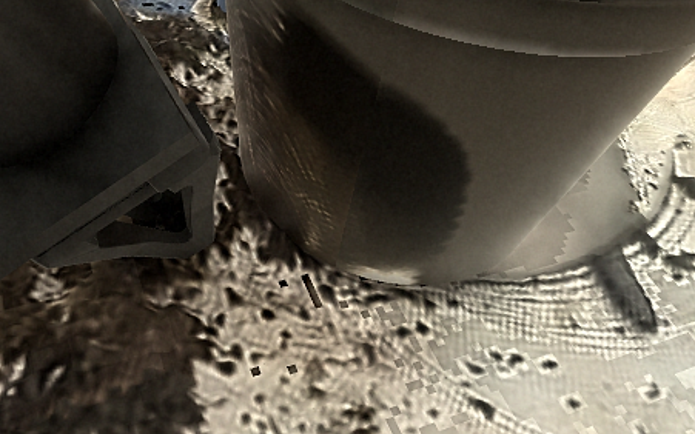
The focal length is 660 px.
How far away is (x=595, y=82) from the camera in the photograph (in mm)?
179

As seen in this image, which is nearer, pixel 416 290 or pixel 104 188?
pixel 104 188

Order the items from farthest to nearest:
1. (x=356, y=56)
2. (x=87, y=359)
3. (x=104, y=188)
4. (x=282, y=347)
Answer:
(x=282, y=347) → (x=87, y=359) → (x=356, y=56) → (x=104, y=188)

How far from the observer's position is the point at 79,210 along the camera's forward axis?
157 millimetres

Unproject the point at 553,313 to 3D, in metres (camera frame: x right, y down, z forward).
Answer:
(0.084, 0.039, 0.281)

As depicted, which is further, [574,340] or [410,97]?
[574,340]

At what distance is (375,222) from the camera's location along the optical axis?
23.7 centimetres

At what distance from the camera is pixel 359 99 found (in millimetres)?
191

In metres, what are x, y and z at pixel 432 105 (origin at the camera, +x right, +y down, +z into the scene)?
(0.023, -0.031, 0.184)

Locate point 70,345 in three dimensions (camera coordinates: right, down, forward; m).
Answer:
(-0.098, 0.045, 0.226)

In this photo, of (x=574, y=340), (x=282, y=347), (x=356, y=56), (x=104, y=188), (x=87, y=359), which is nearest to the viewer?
(x=104, y=188)

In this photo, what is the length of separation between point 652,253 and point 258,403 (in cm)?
19.2

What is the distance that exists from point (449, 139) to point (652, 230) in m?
0.172

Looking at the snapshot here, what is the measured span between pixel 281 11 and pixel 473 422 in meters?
0.158

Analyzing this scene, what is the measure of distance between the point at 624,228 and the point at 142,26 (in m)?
0.263

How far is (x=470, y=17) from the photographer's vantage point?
0.155m

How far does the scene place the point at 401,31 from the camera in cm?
16.6

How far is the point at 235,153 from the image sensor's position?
0.301m

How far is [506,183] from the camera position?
215 mm

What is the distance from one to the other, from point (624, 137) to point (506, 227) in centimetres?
15.6

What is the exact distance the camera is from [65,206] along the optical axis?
0.516 feet
